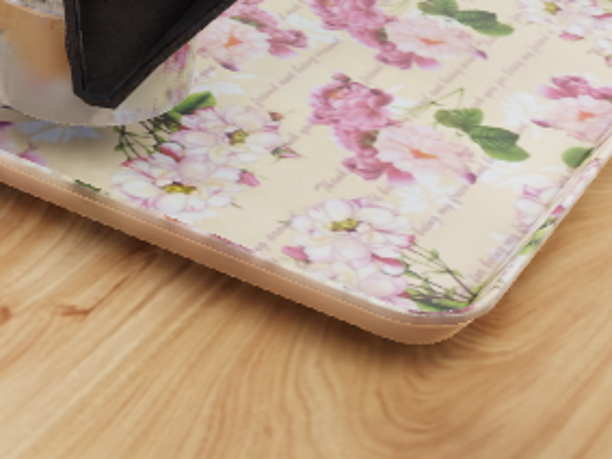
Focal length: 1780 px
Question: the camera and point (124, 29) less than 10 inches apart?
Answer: No.

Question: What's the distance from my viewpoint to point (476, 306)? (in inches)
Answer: That's 19.0 inches.

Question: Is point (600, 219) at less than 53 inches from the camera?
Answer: Yes.

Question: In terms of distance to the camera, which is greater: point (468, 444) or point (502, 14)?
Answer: My answer is point (502, 14).

